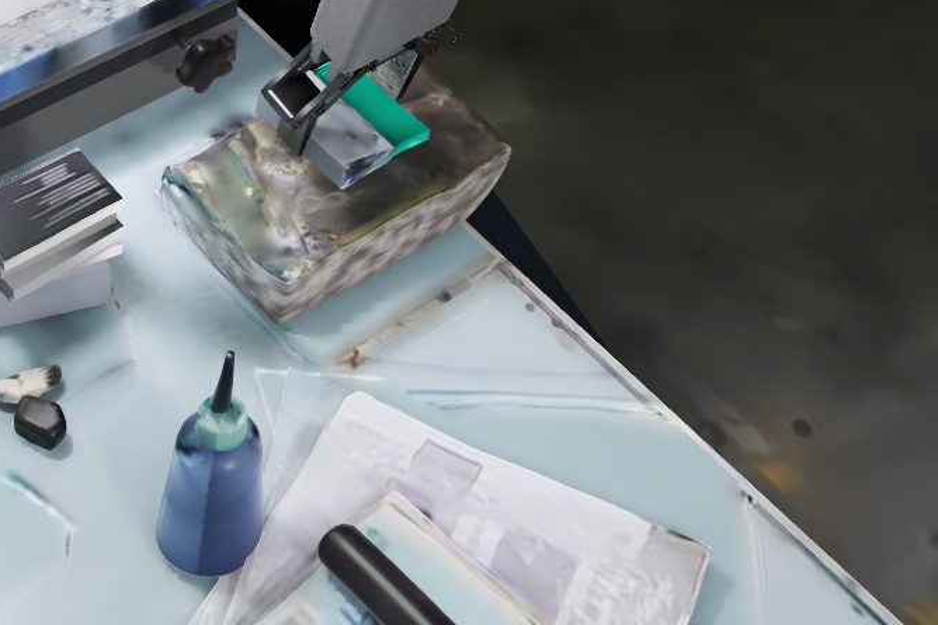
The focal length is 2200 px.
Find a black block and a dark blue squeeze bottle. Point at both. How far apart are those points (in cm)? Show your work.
Black block: at (47, 429), depth ≈ 137.5 cm
Dark blue squeeze bottle: at (214, 492), depth ≈ 128.0 cm
Offset in the image plane ≈ 11.4 cm
Depth offset = 137.5 - 128.0 = 9.5 cm
Distance = sqrt(offset in the image plane^2 + depth offset^2) = sqrt(11.4^2 + 9.5^2) = 14.8 cm
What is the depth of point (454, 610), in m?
1.313
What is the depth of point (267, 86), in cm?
140.2
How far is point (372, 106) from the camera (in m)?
1.500
